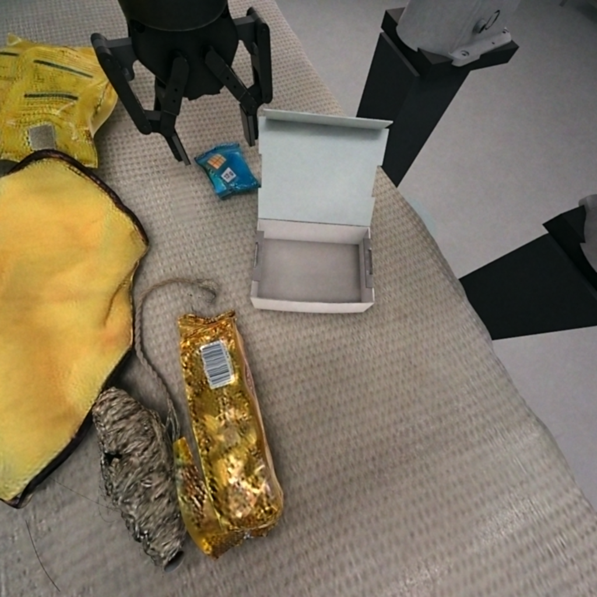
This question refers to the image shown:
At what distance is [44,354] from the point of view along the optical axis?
0.195 meters

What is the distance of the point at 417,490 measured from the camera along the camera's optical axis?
21.7 centimetres

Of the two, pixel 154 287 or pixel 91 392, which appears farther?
pixel 154 287

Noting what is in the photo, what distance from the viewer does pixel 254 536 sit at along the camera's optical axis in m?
0.184

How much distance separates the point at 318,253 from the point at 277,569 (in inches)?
12.16

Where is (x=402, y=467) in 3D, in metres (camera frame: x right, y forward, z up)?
(0.103, 0.222, -0.168)

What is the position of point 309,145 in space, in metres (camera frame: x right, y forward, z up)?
(0.011, 0.224, 0.153)

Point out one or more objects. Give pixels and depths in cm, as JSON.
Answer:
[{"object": "white box", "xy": [325, 181], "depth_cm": 23.8}, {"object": "blue snack packet", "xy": [228, 182], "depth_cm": 29.7}, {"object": "gold foil package", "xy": [224, 371], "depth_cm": 19.1}]

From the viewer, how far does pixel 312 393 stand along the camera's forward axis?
237 millimetres

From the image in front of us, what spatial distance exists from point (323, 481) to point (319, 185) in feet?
0.972

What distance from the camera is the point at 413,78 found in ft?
1.382

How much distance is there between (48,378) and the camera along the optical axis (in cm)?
19.5

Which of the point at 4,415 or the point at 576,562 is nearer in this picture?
the point at 4,415

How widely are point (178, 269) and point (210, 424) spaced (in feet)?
0.588

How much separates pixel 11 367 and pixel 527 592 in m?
0.482

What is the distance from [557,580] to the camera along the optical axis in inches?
7.99

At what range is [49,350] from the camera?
0.650 feet
